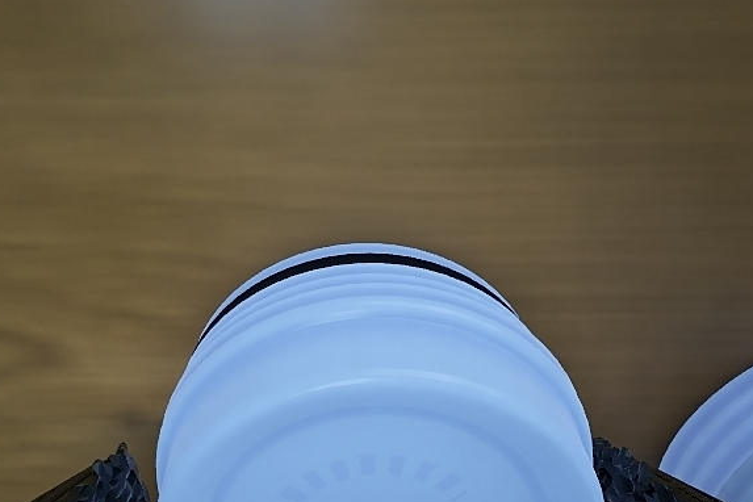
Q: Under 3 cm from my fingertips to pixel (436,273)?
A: No
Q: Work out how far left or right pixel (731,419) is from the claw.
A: Right: 8.1 cm
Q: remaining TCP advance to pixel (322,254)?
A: Around 1.4 cm
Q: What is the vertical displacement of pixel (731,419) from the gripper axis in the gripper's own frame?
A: Up: 0.6 cm
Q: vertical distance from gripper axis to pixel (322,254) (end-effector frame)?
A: Up: 4.3 cm
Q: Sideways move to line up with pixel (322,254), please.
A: Left: 0.9 cm
